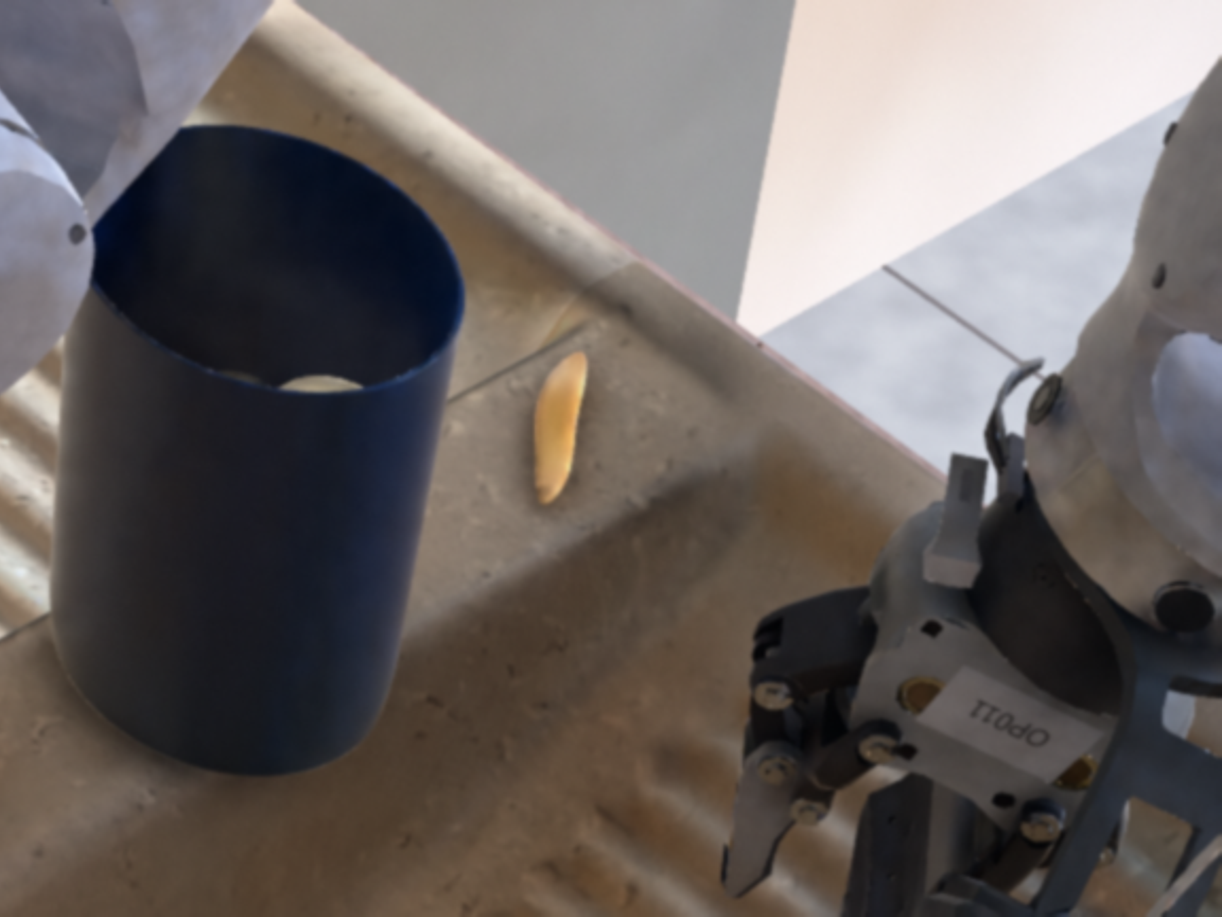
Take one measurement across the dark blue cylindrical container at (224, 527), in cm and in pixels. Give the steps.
Physical size ≈ 16.9 cm
Edges: (180, 761), (299, 138)
Size in pixels = √((299 - 180)² + (761 - 138)²) = 634 px
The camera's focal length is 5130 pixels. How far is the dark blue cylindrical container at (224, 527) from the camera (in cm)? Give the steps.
Distance from the camera = focal length × physical size / size in pixels = 5130 × 16.9 / 634 = 136.7 cm
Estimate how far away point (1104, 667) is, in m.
1.108
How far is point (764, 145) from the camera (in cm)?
279.4
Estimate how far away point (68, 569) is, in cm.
136.8
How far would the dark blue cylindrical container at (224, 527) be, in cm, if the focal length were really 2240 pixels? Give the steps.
Distance from the camera = focal length × physical size / size in pixels = 2240 × 16.9 / 634 = 59.7 cm
